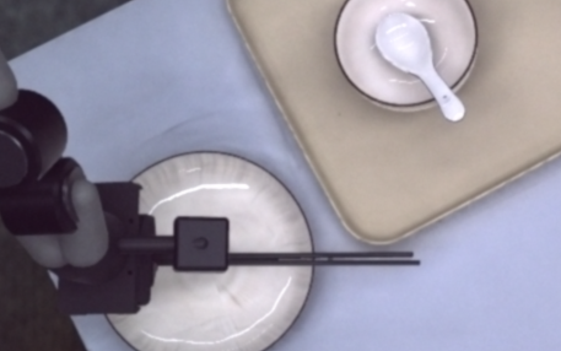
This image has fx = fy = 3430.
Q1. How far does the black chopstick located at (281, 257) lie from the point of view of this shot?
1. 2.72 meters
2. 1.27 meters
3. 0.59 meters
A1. 1

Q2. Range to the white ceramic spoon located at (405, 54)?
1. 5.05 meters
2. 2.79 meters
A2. 2

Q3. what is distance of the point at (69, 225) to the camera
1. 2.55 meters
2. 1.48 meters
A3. 1

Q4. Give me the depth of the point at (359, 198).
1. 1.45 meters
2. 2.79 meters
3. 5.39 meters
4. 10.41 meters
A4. 2

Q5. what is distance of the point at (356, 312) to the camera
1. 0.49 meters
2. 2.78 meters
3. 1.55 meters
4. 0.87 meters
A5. 2

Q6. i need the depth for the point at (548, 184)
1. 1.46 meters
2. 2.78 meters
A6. 2

